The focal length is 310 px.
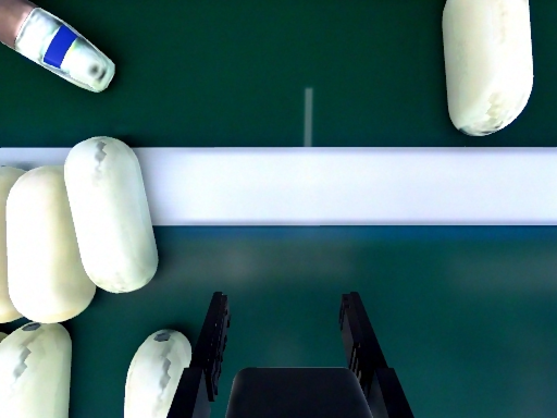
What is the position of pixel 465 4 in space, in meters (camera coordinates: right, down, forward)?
(0.107, -0.117, 0.178)

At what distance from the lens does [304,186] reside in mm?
206

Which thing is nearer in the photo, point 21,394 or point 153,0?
point 21,394

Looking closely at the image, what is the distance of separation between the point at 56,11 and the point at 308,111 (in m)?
0.18

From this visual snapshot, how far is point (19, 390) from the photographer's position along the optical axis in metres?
0.17

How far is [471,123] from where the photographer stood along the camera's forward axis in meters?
0.19

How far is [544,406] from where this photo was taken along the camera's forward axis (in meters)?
0.21

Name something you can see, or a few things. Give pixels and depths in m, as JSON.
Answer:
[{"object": "white rounded shell", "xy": [489, 29], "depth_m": 0.167}]

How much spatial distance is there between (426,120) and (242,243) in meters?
0.15

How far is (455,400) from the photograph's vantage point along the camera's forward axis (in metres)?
0.21

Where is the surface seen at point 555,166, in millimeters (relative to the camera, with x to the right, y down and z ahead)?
(183, -28, 206)

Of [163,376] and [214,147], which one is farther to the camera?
[214,147]

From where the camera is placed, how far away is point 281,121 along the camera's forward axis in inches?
8.17

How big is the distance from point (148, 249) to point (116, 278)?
0.03 metres

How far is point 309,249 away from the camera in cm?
20.8

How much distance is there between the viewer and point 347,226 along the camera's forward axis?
0.21 meters

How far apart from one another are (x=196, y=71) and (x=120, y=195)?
96 mm
